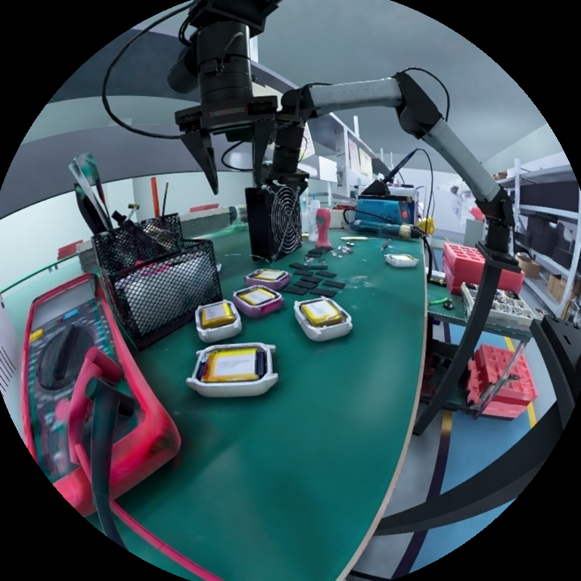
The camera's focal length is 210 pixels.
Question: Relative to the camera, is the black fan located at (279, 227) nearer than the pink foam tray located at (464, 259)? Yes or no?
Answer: Yes.

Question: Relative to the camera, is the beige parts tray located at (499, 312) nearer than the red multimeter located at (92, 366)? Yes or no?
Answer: No.

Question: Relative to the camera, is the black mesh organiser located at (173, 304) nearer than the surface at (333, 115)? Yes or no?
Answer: Yes.

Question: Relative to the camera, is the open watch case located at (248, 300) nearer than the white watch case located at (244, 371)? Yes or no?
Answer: No.

